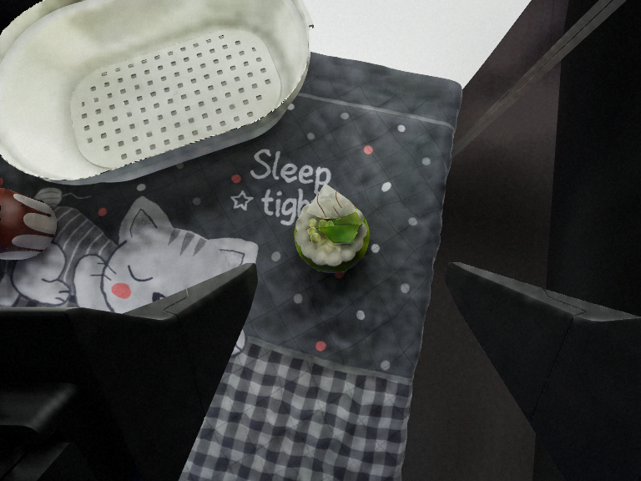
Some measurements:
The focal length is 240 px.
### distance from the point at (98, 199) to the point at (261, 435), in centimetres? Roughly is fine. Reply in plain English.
Looks like 29 cm.

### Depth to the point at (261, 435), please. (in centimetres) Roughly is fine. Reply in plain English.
Roughly 22 cm from the viewpoint.

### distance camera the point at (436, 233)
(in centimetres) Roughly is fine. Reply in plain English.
Its depth is about 25 cm.

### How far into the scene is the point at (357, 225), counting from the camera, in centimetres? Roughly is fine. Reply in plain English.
It's roughly 19 cm from the lens.

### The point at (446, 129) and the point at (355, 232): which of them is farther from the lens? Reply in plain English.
the point at (446, 129)

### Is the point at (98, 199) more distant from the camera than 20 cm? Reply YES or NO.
YES

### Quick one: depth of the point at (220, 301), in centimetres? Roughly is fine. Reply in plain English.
I'd say 8 cm.

